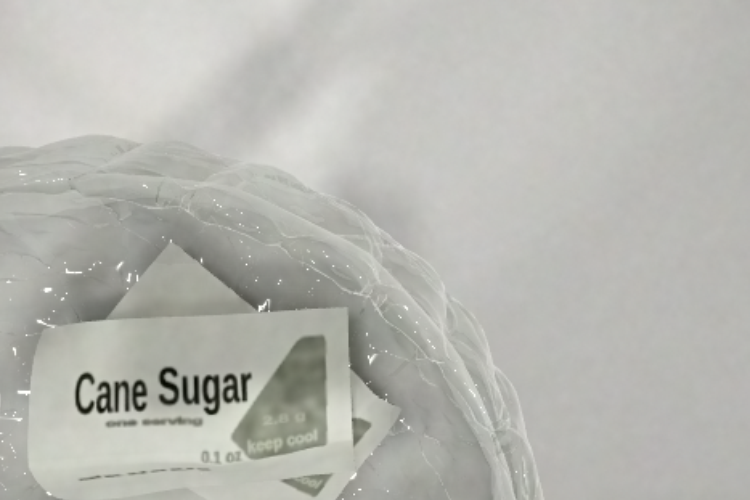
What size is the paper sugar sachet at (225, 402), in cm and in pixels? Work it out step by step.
Physical size ≈ 5.5 cm
Opposite edges: (28, 414), (350, 396)
Apparent size = √((350 − 28)² + (414 − 396)²) = 323 px
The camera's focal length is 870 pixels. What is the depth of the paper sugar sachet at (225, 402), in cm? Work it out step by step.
Depth = focal length × physical size ÷ apparent size = 870 × 5.5 ÷ 323 = 14.8 cm
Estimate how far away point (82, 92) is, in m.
0.151
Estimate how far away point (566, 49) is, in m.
0.148
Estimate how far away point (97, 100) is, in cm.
15.1
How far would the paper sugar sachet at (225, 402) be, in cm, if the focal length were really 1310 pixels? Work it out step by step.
Depth = focal length × physical size ÷ apparent size = 1310 × 5.5 ÷ 323 = 22.3 cm
